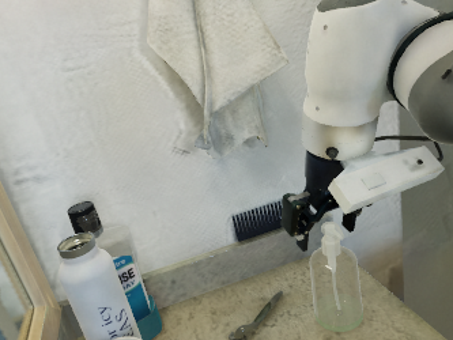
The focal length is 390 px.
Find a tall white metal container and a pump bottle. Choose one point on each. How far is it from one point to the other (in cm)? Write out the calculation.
Tall white metal container: pixel (90, 305), depth ≈ 53.0 cm
Pump bottle: pixel (327, 299), depth ≈ 60.4 cm
Offset in the image plane ≈ 34.0 cm
Depth offset = 60.4 - 53.0 = 7.4 cm
Straight-line distance = √(offset in the image plane² + depth offset²) = √(34.0² + 7.4²) = 34.8 cm
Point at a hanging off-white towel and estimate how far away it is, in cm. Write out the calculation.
Pixel: (237, 44)
Edges: (183, 80), (275, 38)
Apparent size = √((275 - 183)² + (80 - 38)²) = 101 px
Physical size ≈ 14.5 cm
Distance from the camera = focal length · physical size / apparent size = 390 · 14.5 / 101 = 56.0 cm
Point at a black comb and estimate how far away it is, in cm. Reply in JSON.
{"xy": [274, 225], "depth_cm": 78.5}
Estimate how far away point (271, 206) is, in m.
0.776
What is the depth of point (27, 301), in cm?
58.4
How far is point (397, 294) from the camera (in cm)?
95.9
